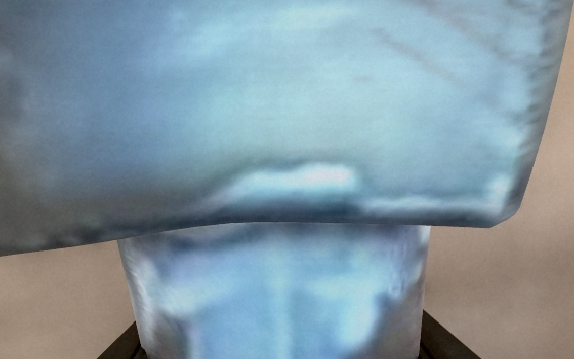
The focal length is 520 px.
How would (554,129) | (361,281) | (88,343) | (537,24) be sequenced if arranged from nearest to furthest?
(537,24) → (361,281) → (554,129) → (88,343)

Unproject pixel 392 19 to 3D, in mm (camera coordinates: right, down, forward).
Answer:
(9, -13, 44)

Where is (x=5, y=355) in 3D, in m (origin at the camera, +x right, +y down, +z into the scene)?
(-0.078, 0.049, 0.142)

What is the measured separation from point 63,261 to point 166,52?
3.80 inches

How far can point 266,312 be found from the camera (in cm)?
6.6

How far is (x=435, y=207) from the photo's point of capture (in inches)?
2.06

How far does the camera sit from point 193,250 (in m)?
0.063

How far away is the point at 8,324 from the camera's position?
0.447ft

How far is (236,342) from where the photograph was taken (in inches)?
2.72

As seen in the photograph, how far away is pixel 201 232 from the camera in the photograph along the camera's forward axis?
6.1 cm

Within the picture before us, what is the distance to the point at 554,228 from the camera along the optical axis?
0.129m

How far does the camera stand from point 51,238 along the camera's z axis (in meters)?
0.063

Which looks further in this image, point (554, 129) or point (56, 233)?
point (554, 129)

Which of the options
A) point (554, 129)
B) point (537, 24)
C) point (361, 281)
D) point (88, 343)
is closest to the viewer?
point (537, 24)

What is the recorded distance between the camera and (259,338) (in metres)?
0.068

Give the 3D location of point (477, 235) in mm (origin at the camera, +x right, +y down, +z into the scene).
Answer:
(46, 14, 129)

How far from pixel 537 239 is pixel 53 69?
11.9 centimetres

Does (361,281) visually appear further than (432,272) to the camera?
No

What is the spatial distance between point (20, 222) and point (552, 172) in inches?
4.34

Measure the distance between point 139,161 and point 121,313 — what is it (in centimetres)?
9.5

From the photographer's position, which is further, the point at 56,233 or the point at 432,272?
the point at 432,272

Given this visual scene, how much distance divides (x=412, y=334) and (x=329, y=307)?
0.014 meters
